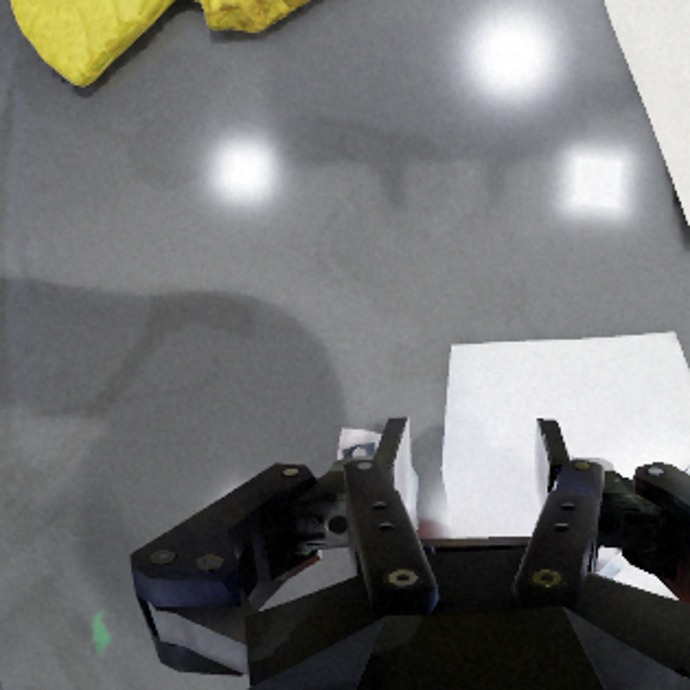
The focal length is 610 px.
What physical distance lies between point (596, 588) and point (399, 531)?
0.040 meters

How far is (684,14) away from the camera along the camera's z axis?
0.833 feet

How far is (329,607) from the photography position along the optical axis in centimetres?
10.9

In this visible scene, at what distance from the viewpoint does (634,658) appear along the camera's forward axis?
0.071 meters

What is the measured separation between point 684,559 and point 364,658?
0.302 feet

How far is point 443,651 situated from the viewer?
0.221 ft

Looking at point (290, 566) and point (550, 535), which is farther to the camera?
point (290, 566)

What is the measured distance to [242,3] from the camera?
0.270 metres

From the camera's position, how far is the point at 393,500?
13.3 centimetres

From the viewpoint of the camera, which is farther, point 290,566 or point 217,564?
point 290,566

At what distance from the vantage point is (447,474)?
333mm

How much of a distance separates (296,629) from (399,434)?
9.0cm

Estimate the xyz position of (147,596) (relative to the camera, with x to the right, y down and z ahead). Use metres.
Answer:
(-0.041, 0.051, 0.115)

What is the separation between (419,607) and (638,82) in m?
0.282

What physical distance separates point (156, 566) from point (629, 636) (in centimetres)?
8.7

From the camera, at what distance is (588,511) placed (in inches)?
4.69

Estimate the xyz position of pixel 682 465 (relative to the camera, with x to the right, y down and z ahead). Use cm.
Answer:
(18.9, 7.6, 31.2)

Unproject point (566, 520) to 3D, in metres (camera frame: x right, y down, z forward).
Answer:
(0.043, 0.037, 0.117)

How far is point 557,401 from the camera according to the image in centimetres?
31.4
